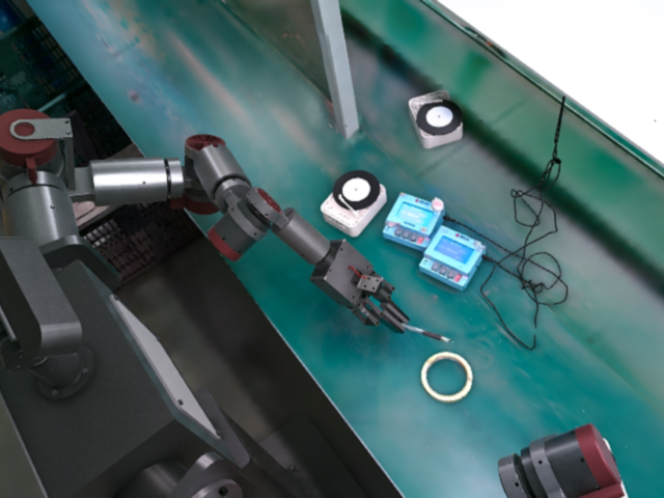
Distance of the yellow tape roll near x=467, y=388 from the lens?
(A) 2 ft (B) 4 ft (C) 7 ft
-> B
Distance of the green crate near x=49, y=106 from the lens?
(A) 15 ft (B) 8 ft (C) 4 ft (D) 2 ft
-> B
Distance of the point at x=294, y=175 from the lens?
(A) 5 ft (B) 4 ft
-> A
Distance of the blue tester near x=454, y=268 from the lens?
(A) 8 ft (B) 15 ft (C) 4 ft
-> C
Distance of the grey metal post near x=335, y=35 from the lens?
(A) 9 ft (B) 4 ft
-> B
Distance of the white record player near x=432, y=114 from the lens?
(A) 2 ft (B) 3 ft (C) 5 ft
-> C
